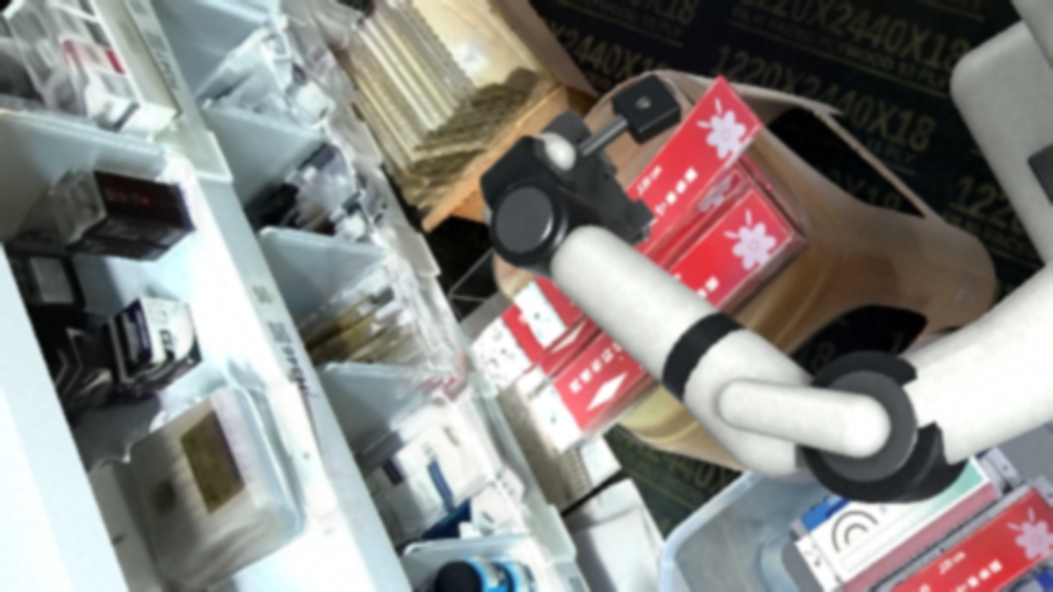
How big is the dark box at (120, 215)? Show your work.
Real size ≈ 12.9 cm
Endpoints: (53, 207), (192, 225)
Size in the image = √((192 − 53)² + (225 − 207)²) = 140 px
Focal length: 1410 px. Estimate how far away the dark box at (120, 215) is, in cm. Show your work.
Depth = focal length × real size ÷ size in the image = 1410 × 12.9 ÷ 140 = 129.9 cm
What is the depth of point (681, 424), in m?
1.29
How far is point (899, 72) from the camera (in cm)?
165.8
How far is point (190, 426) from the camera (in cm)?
129.9
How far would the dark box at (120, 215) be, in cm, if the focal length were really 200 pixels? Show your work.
Depth = focal length × real size ÷ size in the image = 200 × 12.9 ÷ 140 = 18.4 cm
